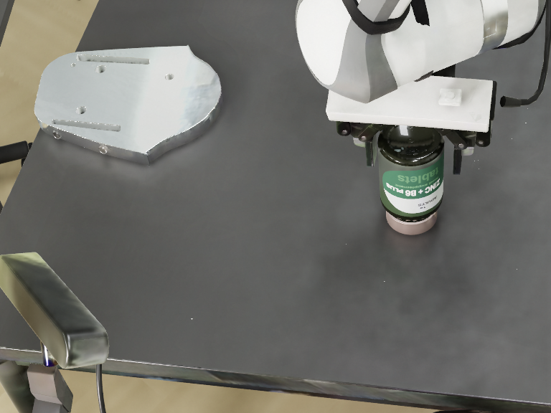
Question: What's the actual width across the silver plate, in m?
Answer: 0.226

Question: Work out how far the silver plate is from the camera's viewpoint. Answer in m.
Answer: 1.195

